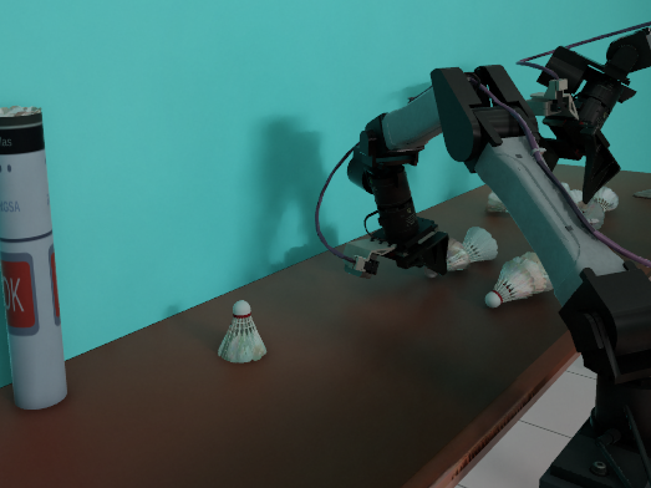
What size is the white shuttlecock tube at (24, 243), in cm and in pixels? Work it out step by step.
Physical span ≈ 33.3 cm
Opposite edges: (13, 117), (40, 408)
Apparent span = √((40 − 13)² + (408 − 117)²) = 292 px
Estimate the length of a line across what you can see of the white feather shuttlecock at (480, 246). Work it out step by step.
Physical span ≈ 6.1 cm
Opposite edges: (471, 227), (487, 259)
Apparent span = √((487 − 471)² + (259 − 227)²) = 36 px
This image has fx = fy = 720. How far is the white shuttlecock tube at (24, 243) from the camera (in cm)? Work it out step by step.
Distance from the camera = focal length × physical span / apparent span = 720 × 33.3 / 292 = 82.1 cm
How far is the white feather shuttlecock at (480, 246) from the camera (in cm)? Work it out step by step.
Distance from the camera = focal length × physical span / apparent span = 720 × 6.1 / 36 = 122.0 cm
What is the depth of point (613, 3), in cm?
249.5
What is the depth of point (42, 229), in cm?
80.1
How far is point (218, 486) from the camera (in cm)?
67.7
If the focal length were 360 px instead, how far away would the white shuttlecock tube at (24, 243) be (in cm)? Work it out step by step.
Distance from the camera = focal length × physical span / apparent span = 360 × 33.3 / 292 = 41.1 cm
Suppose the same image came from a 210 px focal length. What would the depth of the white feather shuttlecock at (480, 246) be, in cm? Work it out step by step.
Distance from the camera = focal length × physical span / apparent span = 210 × 6.1 / 36 = 35.6 cm
